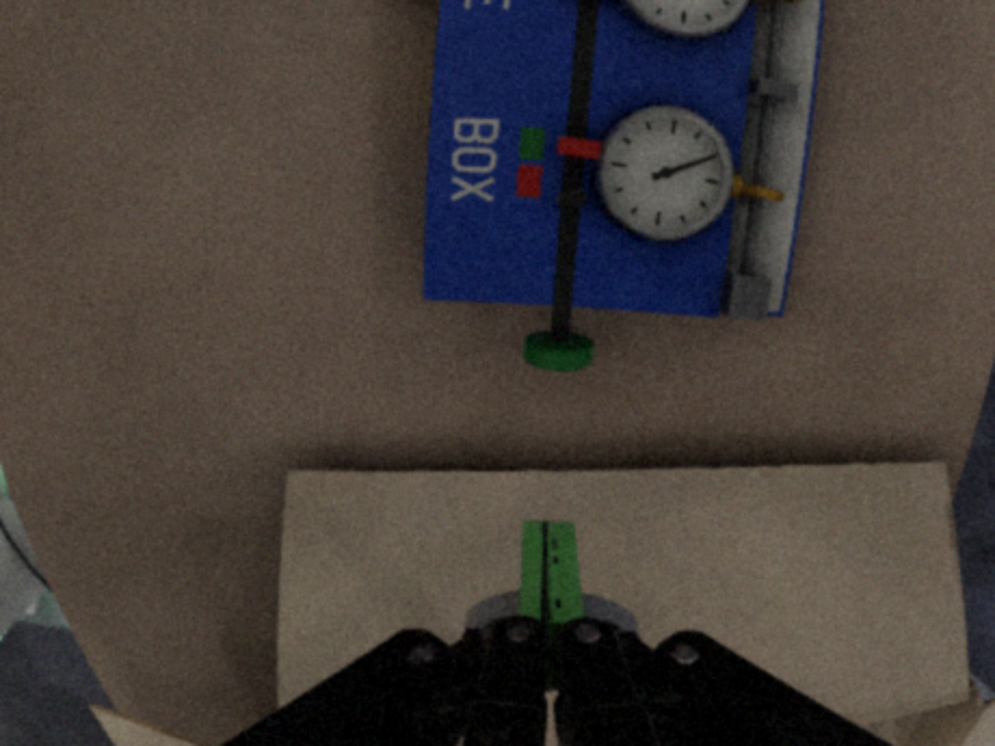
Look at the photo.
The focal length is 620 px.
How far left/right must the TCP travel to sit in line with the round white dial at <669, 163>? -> 4.5 cm to the right
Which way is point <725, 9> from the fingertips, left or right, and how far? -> 6.3 cm to the right
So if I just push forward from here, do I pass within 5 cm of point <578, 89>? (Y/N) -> N
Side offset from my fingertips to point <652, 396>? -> 5.0 cm to the right
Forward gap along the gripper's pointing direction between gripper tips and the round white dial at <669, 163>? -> Roughly 7.7 cm
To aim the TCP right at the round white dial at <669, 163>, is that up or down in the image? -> Up
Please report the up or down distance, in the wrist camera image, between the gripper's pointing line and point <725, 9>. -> 15.3 cm up
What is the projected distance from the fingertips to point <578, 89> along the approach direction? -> Roughly 8.2 cm
